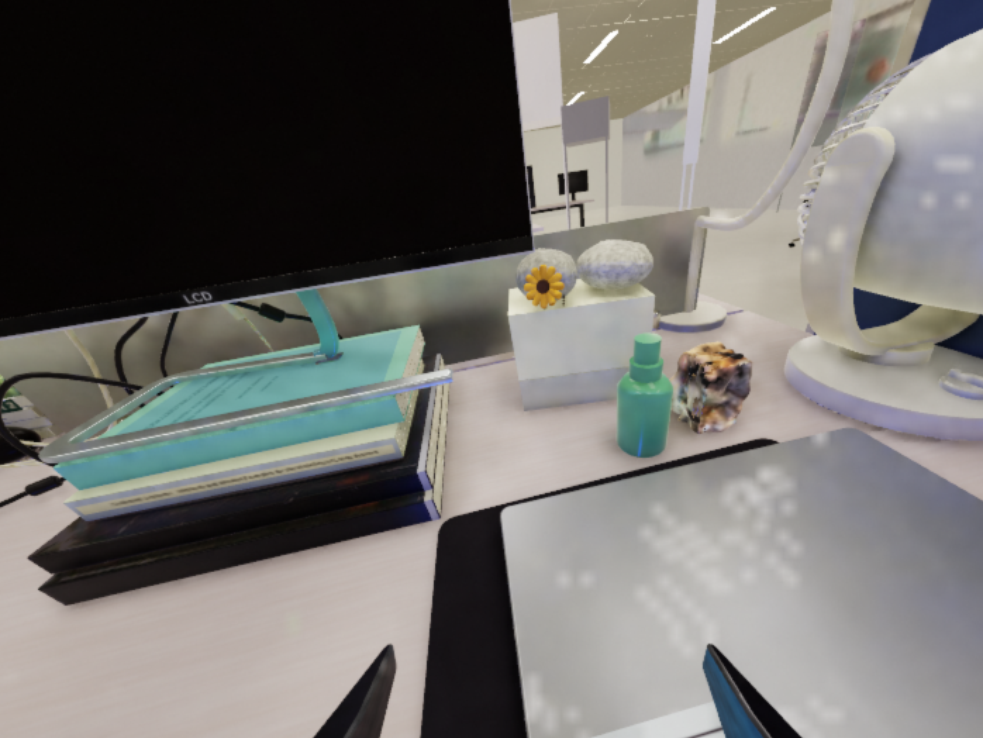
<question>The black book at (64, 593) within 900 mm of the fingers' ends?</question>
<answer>yes</answer>
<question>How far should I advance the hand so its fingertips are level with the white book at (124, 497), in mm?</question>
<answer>153 mm forward.</answer>
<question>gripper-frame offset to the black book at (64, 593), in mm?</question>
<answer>The fingertips will meet the black book at (64, 593) after a gripper-frame move of 355 mm to the left, 120 mm down and 122 mm forward.</answer>
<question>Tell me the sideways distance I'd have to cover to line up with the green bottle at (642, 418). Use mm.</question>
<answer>About 95 mm to the right, I think.</answer>
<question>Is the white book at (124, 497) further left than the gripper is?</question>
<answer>yes</answer>
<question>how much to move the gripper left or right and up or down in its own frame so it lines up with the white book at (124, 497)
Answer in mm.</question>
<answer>It's 321 mm to the left and 58 mm down in the gripper's frame.</answer>
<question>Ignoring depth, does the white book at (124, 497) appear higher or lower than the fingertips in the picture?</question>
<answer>In the picture, the white book at (124, 497) appears higher than the fingertips.</answer>
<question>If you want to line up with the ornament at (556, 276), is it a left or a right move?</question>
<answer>Pretty sure it's right.</answer>
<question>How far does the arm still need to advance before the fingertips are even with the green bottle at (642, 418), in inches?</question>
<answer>7.7 in in the pointing direction.</answer>
